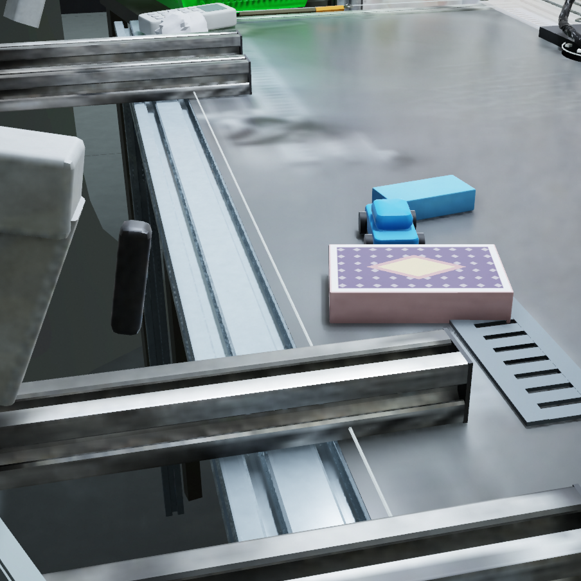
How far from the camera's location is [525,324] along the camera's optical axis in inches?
18.07

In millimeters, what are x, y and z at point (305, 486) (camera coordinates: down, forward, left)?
(76, 357, -6)

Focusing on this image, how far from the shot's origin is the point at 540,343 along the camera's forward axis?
0.443 m

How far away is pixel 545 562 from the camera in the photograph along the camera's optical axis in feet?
0.911

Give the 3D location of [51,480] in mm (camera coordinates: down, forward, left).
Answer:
(74, 358, 93)

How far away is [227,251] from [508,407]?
212mm

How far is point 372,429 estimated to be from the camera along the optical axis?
38.1cm

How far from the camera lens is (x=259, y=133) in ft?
2.452

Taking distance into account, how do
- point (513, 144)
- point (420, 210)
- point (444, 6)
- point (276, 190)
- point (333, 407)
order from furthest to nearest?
point (444, 6) > point (513, 144) > point (276, 190) > point (420, 210) > point (333, 407)

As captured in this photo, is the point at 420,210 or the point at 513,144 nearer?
the point at 420,210

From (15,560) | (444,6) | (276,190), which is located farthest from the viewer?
(444,6)

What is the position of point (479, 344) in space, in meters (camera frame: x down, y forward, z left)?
(0.026, 0.443, -0.091)

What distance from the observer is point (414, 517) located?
0.294 meters

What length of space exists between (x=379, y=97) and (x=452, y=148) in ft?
0.496

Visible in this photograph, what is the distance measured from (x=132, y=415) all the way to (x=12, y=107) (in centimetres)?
53.2

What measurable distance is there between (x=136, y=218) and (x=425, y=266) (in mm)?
815

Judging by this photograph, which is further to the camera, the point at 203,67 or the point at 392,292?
the point at 203,67

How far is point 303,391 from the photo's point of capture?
364 mm

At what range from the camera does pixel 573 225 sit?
0.574 m

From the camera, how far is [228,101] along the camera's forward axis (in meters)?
0.829

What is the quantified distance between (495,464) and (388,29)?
2.678ft

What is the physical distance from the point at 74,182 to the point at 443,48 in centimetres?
79.5

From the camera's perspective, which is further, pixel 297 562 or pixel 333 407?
pixel 333 407
